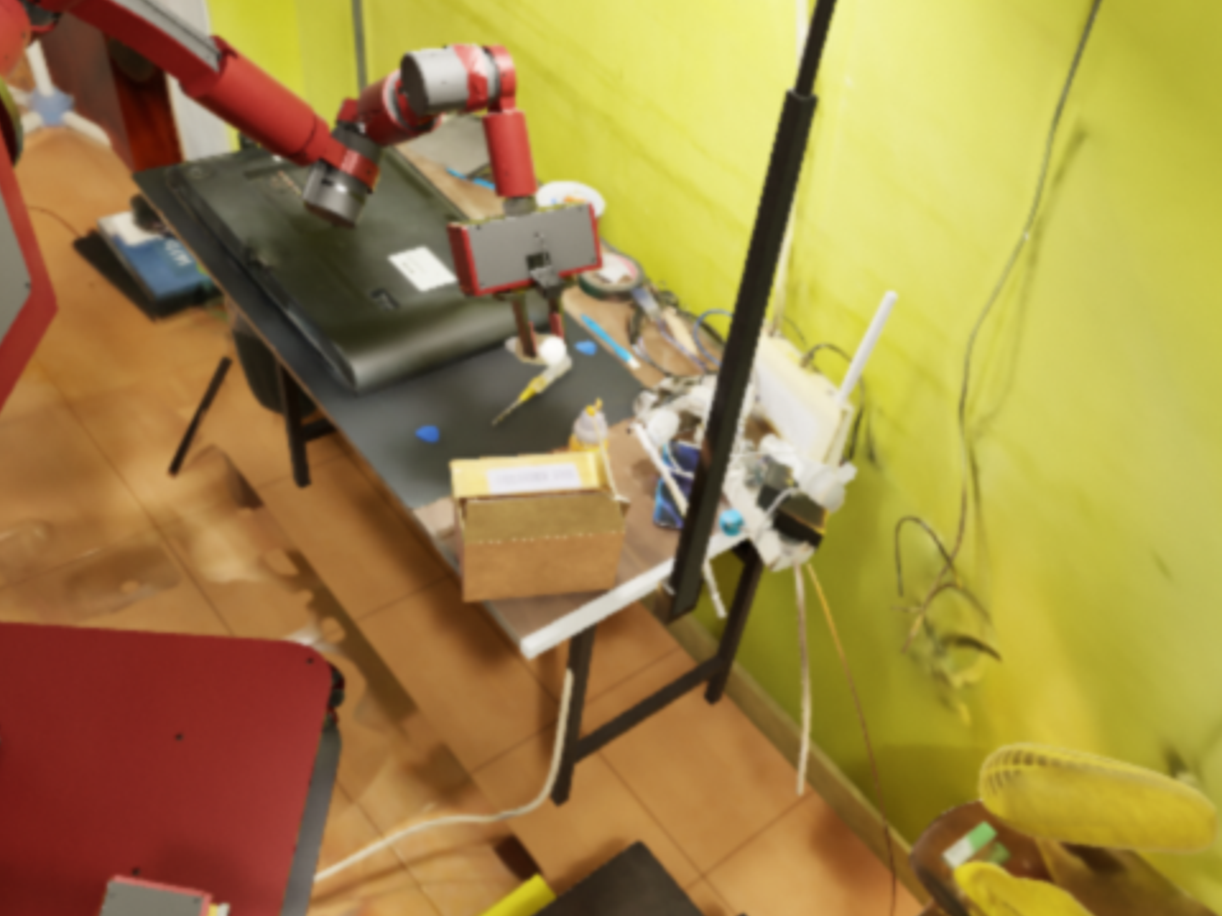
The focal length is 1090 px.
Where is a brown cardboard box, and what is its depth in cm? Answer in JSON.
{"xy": [542, 552], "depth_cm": 125.7}
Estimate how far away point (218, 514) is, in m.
2.160
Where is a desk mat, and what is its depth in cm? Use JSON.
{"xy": [463, 432], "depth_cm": 146.1}
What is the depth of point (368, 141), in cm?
134.5
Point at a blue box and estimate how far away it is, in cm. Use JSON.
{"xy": [146, 258], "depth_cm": 248.8}
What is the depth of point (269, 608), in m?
2.048
